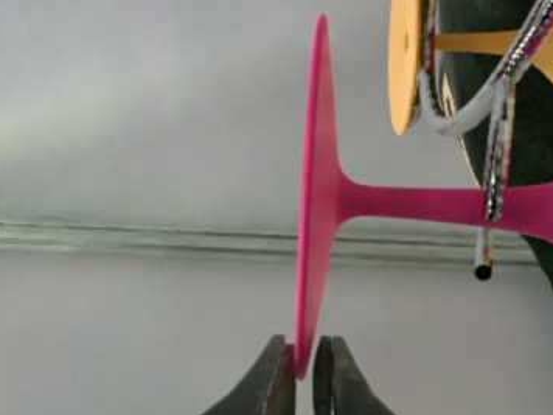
**How far back from the lens is the silver wine glass rack @ <491, 98>? Round it.**
~17 cm.

**How far back from the lens is point <347, 112>? Round it.**
~77 cm.

**How far back from the lens is point <542, 389>? Round it.**
~70 cm.

**How far back from the lens is point <541, 265>? Round it.**
~44 cm.

**How far back from the lens is point <0, 97>? Round it.**
~78 cm.

**How far back from the lens is point <434, 310>? Round it.**
~79 cm.

**Tell me if point <174, 20> is farther away than point <260, 224>. Write 1 for yes and 0 for no.**
0

**need distance the silver wine glass rack @ <491, 98> to point <0, 97>
Round it.**
~71 cm.

